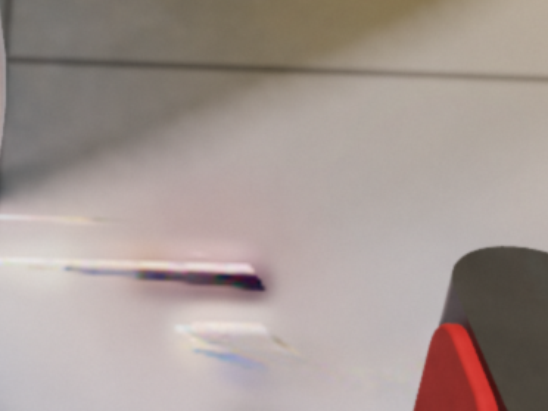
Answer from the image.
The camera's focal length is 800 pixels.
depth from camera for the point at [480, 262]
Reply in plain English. The camera is separated from the point at [480, 262] by 14.3 cm.
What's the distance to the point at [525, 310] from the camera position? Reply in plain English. The estimated depth of the point at [525, 310] from the camera is 13.3 cm.
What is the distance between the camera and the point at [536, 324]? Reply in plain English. The point at [536, 324] is at a depth of 13.0 cm.
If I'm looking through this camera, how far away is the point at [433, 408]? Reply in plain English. The range from the camera to the point at [433, 408] is 13.6 cm.
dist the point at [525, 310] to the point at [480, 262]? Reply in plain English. The vector from the point at [525, 310] to the point at [480, 262] has a length of 1.3 cm.
